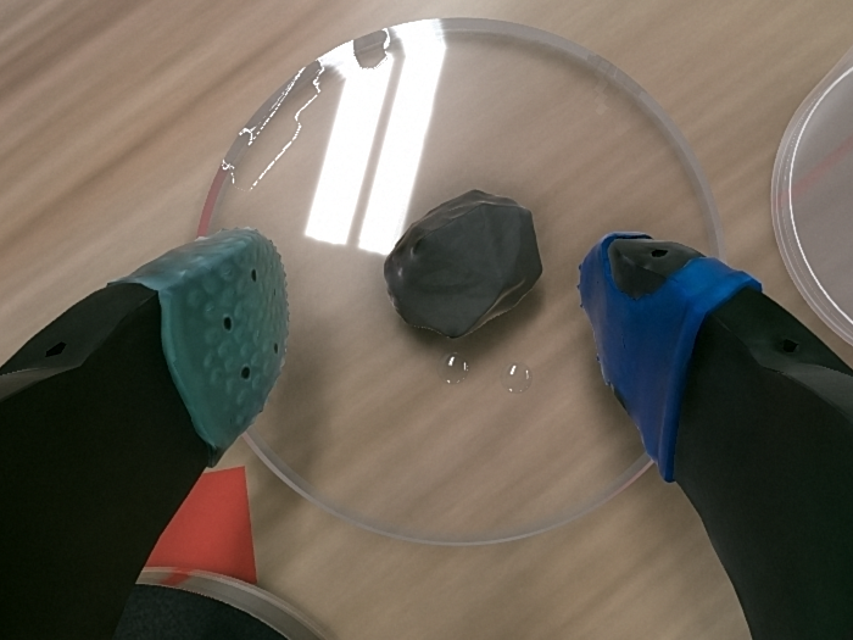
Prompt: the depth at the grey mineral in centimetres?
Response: around 12.3 centimeters

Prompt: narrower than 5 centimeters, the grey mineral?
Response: yes

